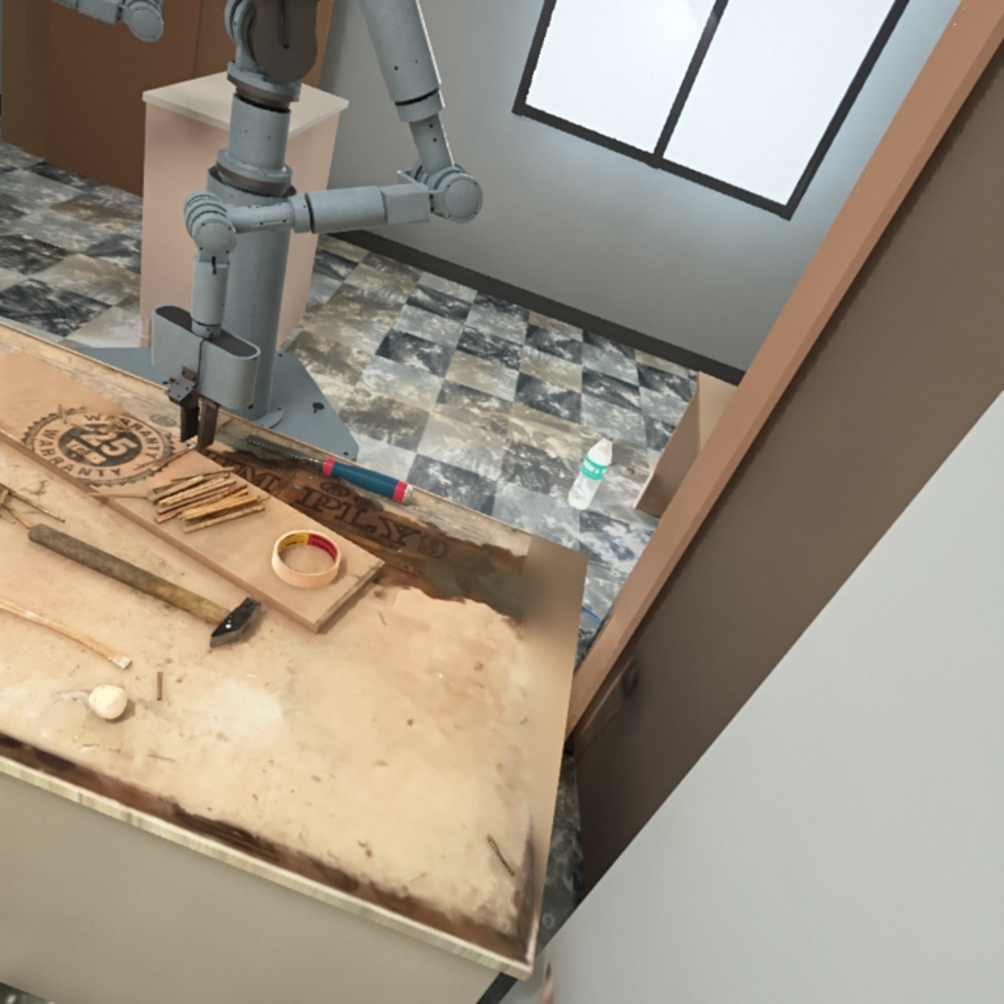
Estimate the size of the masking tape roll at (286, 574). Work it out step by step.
Actual size ≈ 9.0 cm
Edge pixels: (274, 550), (338, 566)
Size in the image = √((338 - 274)² + (566 - 550)²) = 66 px
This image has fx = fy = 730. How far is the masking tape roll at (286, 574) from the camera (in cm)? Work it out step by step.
Depth = focal length · actual size / size in the image = 730 · 9.0 / 66 = 99.5 cm
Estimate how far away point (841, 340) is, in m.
1.057
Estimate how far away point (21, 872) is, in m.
0.822
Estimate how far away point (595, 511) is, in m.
2.461
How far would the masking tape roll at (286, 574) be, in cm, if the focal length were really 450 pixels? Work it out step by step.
Depth = focal length · actual size / size in the image = 450 · 9.0 / 66 = 61.4 cm
